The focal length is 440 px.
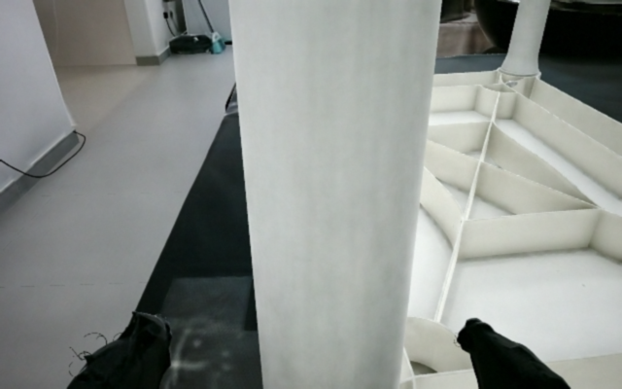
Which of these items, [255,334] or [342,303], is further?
[255,334]

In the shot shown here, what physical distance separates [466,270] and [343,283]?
275 mm

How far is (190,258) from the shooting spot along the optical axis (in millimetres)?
358

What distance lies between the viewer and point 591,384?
23.5cm

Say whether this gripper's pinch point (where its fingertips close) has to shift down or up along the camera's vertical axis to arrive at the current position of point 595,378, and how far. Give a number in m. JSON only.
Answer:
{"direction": "down", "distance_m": 0.063}

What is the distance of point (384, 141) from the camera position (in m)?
0.071

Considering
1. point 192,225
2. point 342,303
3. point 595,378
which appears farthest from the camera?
point 192,225

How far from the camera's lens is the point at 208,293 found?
32.3 cm

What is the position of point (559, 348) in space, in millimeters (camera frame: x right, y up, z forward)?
(152, -94, 271)

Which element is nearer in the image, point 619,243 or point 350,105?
point 350,105

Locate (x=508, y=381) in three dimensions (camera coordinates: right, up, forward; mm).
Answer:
(41, -39, 91)

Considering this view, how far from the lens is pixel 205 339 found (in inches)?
11.27

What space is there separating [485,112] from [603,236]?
0.953 ft

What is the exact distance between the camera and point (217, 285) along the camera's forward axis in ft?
1.082

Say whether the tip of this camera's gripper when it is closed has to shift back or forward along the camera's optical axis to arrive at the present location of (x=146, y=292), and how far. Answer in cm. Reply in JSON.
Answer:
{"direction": "forward", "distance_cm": 20.8}

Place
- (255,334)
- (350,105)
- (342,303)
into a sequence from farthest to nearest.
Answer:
(255,334) → (342,303) → (350,105)

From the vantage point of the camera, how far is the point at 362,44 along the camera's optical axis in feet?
0.203

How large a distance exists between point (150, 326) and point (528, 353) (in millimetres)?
86

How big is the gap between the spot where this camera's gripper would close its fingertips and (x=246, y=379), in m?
0.168

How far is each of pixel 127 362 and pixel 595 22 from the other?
97.0 cm

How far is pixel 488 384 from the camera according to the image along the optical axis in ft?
0.332

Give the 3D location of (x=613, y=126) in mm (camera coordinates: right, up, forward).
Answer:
(333, 74, 485)

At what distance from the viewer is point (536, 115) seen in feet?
1.743

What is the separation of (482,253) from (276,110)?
1.032 ft

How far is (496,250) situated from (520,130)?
0.269 m

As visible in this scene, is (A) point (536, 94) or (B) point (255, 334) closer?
(B) point (255, 334)

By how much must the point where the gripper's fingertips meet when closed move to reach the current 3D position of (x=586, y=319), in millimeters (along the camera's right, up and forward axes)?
(179, -48, 174)
